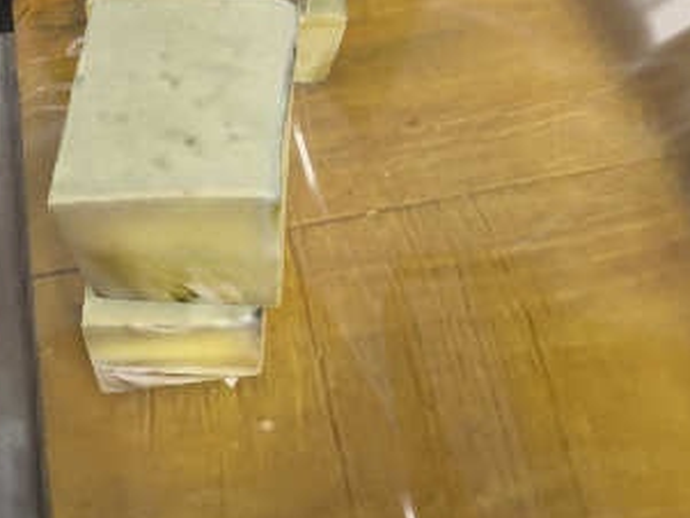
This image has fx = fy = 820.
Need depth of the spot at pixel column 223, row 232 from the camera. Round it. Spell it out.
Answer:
Twenty-three centimetres
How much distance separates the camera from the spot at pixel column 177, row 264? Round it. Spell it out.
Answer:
Twenty-five centimetres
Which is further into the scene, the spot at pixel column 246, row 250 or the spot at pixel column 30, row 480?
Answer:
The spot at pixel column 30, row 480
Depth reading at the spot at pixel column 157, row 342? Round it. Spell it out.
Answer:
Twenty-eight centimetres
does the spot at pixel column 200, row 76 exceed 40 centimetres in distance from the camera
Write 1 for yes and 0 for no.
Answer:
0
